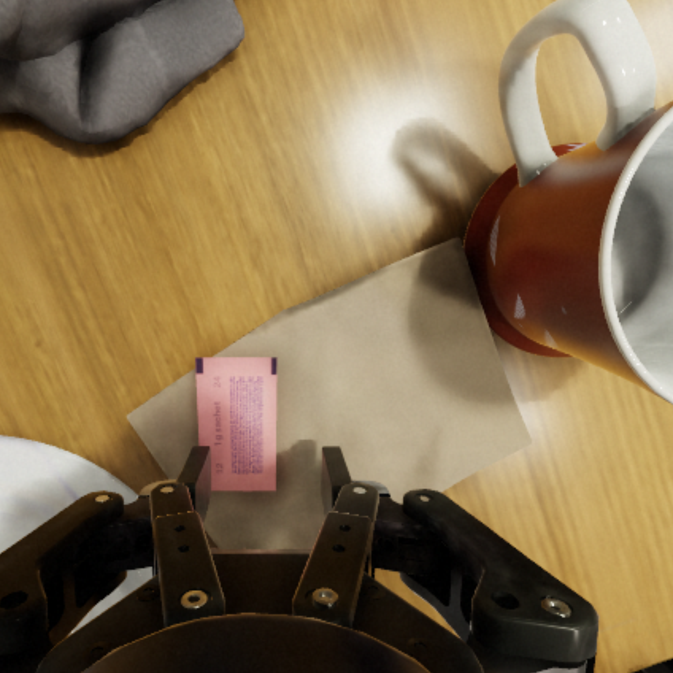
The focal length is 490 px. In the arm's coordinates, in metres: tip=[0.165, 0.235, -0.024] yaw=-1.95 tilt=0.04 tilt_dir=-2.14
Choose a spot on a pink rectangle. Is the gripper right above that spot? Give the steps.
Pink rectangle: at (234, 396)
Spot straight below the gripper: (265, 452)
Gap right in the picture: about -0.014 m
Gap up in the picture: about 0.027 m
Picture right, in the arm's axes = (cos(yaw), sin(yaw)) = (cos(-1.95), sin(-1.95)) = (-0.370, -0.929)
Picture up, in the arm's axes = (-sin(yaw), cos(yaw)) = (0.929, -0.370)
Move = gap right * picture right + gap up * picture up = -0.014 * (-0.370, -0.929) + 0.027 * (0.929, -0.370) = (0.030, 0.003) m
Goal = tip + move = (0.165, 0.235) + (0.030, 0.003) = (0.195, 0.238) m
Length of the move = sqrt(0.030^2 + 0.003^2) = 0.030 m
Lined up (within 0.02 m)? 0.030 >= 0.02, so no
